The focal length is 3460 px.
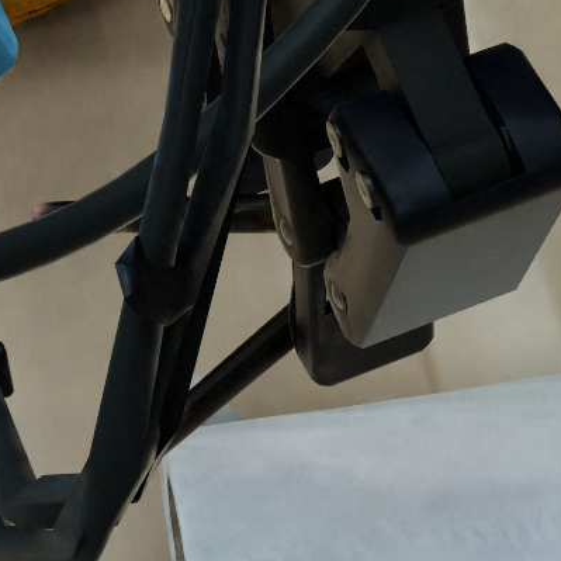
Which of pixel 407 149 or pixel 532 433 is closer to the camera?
pixel 407 149

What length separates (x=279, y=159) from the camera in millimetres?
499

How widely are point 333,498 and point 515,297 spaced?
10.6cm

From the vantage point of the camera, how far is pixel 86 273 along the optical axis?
0.694 m

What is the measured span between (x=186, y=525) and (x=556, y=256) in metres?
0.132

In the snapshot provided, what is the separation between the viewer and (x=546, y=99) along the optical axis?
0.456m

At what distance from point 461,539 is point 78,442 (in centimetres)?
10.4

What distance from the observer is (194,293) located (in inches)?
11.33

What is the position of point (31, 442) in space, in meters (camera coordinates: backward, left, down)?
(-0.670, 0.048, 0.031)

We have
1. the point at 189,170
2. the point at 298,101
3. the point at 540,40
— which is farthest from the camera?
the point at 540,40

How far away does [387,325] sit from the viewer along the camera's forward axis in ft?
1.615

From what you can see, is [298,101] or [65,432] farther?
[65,432]

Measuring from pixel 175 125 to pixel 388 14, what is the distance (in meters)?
0.180

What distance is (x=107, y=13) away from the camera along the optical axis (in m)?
0.736

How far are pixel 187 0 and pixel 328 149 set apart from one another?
30.0 centimetres

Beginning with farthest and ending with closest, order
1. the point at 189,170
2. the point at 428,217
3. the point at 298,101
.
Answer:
the point at 298,101 → the point at 428,217 → the point at 189,170

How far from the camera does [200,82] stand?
0.916ft

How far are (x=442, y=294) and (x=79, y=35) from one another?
0.259 meters

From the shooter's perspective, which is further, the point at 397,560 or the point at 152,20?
the point at 152,20

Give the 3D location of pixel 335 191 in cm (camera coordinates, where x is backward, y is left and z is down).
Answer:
(-51.2, -0.8, -1.3)

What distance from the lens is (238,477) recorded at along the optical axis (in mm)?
598

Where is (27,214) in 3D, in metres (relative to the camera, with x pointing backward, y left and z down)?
(-0.704, 0.051, -0.013)

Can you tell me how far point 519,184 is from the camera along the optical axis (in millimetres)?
453
